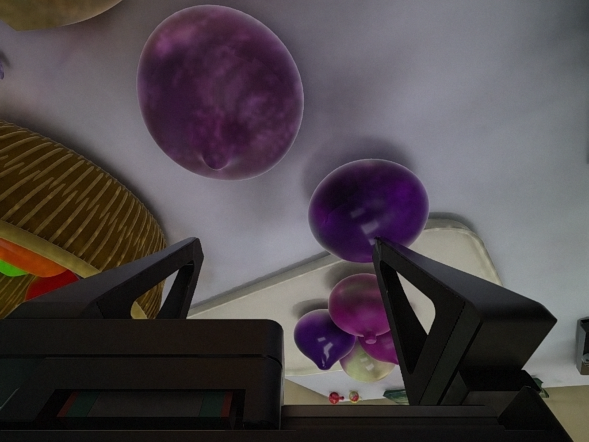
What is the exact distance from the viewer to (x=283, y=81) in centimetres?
11.3

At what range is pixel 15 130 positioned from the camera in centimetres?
17.7

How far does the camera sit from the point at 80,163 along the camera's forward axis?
0.623 ft

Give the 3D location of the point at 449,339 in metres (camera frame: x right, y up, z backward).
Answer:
(0.044, -0.034, -0.077)

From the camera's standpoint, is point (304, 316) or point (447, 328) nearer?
point (447, 328)

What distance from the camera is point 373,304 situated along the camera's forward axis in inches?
9.77

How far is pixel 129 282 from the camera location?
0.08 m

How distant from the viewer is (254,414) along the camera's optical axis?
0.148 ft

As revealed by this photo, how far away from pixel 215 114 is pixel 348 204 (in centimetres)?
8.7

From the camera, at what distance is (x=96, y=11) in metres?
0.12

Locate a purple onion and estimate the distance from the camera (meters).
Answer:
(362,189), 0.154 meters

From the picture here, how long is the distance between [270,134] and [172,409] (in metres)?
0.10

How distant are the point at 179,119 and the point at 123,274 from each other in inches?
2.50

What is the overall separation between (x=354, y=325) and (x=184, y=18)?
0.839 ft

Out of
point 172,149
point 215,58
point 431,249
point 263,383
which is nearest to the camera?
point 263,383

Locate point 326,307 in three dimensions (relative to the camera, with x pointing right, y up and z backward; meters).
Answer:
(0.042, -0.112, -0.351)

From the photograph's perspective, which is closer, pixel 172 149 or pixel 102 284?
pixel 102 284

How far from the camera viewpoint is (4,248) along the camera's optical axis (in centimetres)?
22.1
